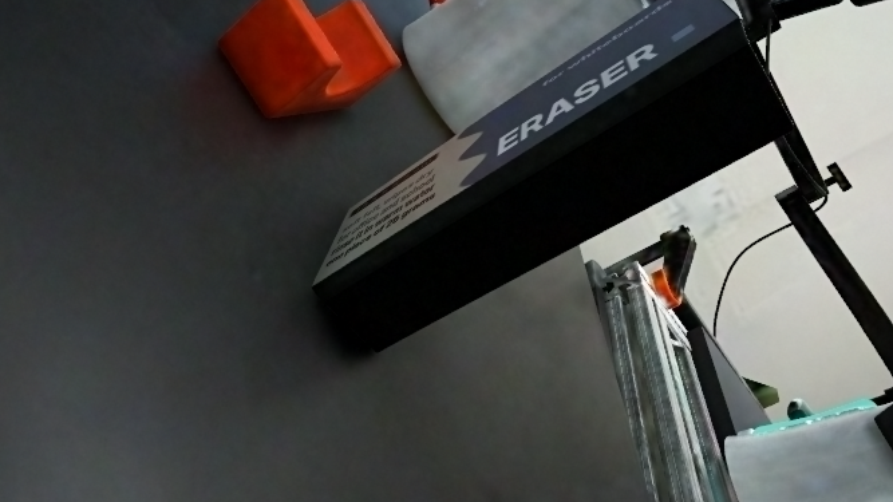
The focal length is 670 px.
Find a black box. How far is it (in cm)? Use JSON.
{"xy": [596, 170], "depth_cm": 16.0}
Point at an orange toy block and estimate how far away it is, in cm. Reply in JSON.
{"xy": [300, 72], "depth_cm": 20.9}
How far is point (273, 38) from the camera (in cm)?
20.8
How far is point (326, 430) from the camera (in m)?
0.169
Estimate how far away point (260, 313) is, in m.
0.171
